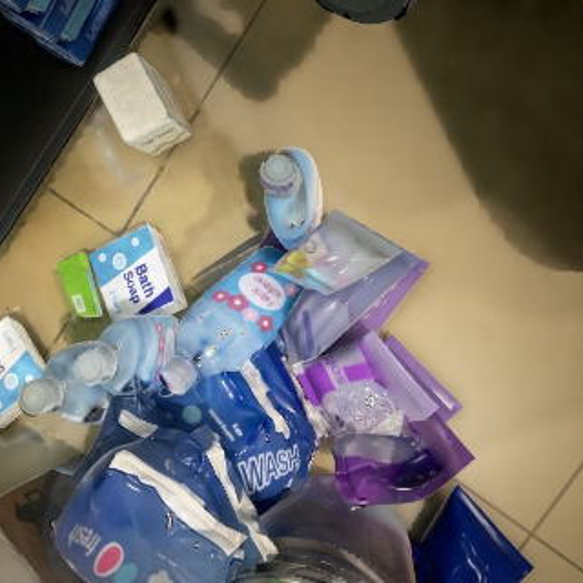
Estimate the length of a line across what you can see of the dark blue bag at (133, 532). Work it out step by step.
Physical span ≈ 14.4 cm
Opposite edges: (69, 565), (223, 487)
Span in pixels = √((223 − 69)² + (565 − 487)²) = 173 px
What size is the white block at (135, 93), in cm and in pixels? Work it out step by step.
Physical span ≈ 11.0 cm
Opposite edges: (118, 60), (165, 150)
Span in pixels = √((165 − 118)² + (150 − 60)²) = 102 px
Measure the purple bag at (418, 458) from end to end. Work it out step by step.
Physical span ≈ 12.3 cm
Opposite edges: (335, 479), (466, 447)
Span in pixels = √((466 − 335)² + (479 − 447)²) = 135 px
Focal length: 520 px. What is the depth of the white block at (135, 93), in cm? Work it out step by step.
Depth = focal length × physical span / span in pixels = 520 × 11.0 / 102 = 56.1 cm
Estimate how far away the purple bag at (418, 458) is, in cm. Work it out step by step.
Depth = focal length × physical span / span in pixels = 520 × 12.3 / 135 = 47.4 cm
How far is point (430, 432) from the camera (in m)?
0.47
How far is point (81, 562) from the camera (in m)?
0.41
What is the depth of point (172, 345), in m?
0.57
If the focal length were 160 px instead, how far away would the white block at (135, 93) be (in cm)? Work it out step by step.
Depth = focal length × physical span / span in pixels = 160 × 11.0 / 102 = 17.3 cm
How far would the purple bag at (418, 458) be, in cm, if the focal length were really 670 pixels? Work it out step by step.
Depth = focal length × physical span / span in pixels = 670 × 12.3 / 135 = 61.0 cm
